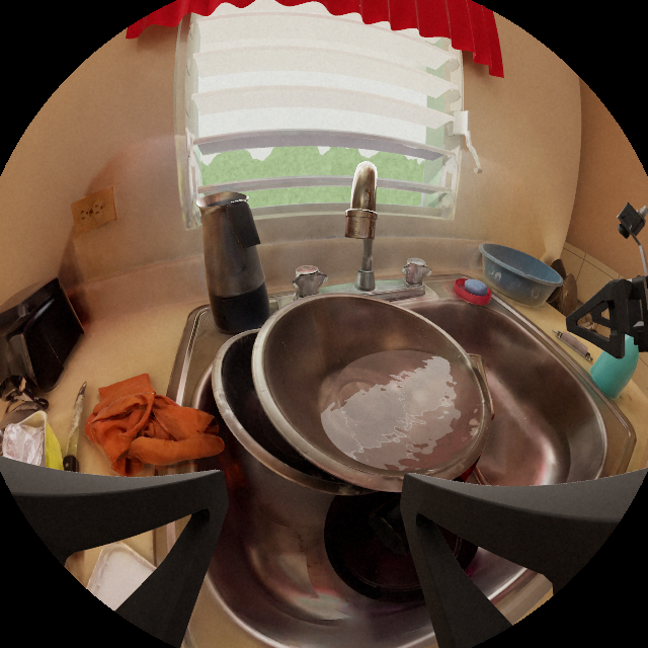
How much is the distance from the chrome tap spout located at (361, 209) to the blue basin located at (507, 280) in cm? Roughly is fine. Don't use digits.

forty-five centimetres

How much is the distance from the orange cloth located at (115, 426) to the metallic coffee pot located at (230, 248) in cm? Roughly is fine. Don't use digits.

twenty-five centimetres

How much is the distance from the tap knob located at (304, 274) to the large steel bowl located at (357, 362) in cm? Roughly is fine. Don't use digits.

sixteen centimetres

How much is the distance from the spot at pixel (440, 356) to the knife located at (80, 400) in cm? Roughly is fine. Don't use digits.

fifty-two centimetres

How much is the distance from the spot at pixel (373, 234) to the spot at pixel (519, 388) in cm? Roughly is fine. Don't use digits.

forty-six centimetres

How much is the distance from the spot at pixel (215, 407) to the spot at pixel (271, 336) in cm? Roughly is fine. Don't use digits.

fourteen centimetres

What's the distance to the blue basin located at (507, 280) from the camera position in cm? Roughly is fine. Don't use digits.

forty-two centimetres

